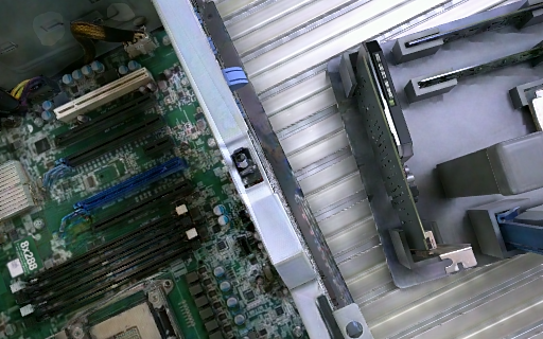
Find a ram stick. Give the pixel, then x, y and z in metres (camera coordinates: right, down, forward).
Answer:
[472,71], at (0.164, -0.080, 0.359)

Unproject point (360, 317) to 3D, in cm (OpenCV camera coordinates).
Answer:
(4.5, 7.5, 22.2)

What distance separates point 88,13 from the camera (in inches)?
13.20

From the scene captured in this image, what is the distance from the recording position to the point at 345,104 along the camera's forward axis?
38.6 cm

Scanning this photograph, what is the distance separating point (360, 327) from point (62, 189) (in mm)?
277

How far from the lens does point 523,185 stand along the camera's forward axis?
0.236 meters

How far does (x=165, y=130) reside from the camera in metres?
0.378

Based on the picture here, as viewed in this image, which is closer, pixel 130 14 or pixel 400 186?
pixel 400 186

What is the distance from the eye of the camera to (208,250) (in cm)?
36.4

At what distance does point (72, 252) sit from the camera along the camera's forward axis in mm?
372

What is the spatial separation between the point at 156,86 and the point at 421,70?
9.12 inches

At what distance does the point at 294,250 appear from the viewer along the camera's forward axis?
212mm

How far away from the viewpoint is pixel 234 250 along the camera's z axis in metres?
0.363

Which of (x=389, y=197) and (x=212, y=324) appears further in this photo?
(x=389, y=197)

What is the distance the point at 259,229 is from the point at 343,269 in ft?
0.613

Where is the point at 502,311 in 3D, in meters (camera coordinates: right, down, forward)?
(0.193, 0.119, 0.367)

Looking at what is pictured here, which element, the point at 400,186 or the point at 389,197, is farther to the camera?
the point at 389,197

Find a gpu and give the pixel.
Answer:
(387, 153)

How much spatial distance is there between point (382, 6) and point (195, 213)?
0.249 metres
